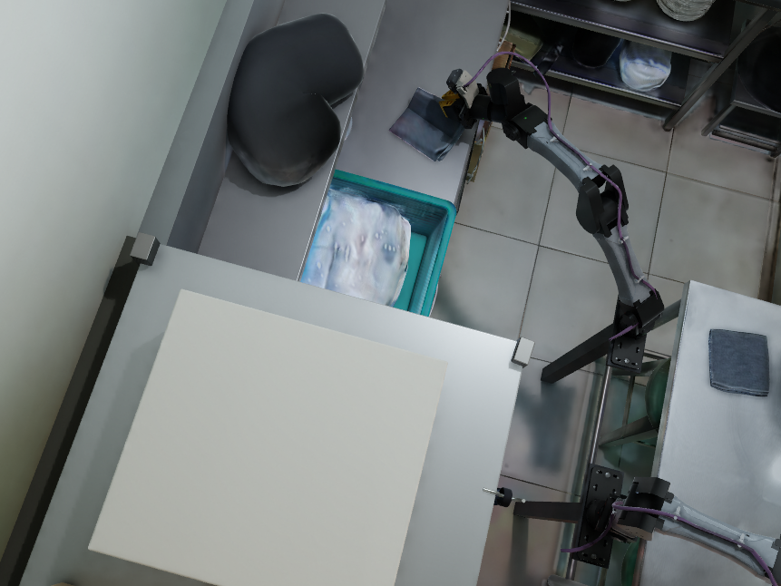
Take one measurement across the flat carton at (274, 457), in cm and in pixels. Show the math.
True size ≈ 34.9 cm
Opposite edges: (133, 419), (415, 496)
Size in pixels = √((415 − 133)² + (496 − 419)²) = 292 px
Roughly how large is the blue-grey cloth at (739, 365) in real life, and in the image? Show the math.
True size ≈ 14.5 cm
Opposite edges: (739, 332), (739, 393)
Size in pixels = 393 − 332 = 61 px
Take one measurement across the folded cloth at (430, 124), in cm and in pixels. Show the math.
True size ≈ 14.9 cm
Opposite edges: (406, 108), (456, 142)
Size in pixels = √((456 − 406)² + (142 − 108)²) = 60 px
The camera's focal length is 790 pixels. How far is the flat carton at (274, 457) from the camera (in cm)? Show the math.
Depth = focal length × true size / size in pixels = 790 × 34.9 / 292 = 94.4 cm
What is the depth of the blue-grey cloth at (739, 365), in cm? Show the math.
Depth = focal length × true size / size in pixels = 790 × 14.5 / 61 = 187.8 cm
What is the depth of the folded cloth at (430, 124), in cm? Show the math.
Depth = focal length × true size / size in pixels = 790 × 14.9 / 60 = 196.2 cm
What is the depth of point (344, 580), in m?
0.91
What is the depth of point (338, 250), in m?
1.72
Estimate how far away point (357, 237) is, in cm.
173.9
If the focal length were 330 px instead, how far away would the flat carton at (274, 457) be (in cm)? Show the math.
Depth = focal length × true size / size in pixels = 330 × 34.9 / 292 = 39.4 cm
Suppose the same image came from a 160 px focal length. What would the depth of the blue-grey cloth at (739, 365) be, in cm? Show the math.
Depth = focal length × true size / size in pixels = 160 × 14.5 / 61 = 38.0 cm
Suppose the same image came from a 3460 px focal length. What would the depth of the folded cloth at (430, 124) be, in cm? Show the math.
Depth = focal length × true size / size in pixels = 3460 × 14.9 / 60 = 859.2 cm
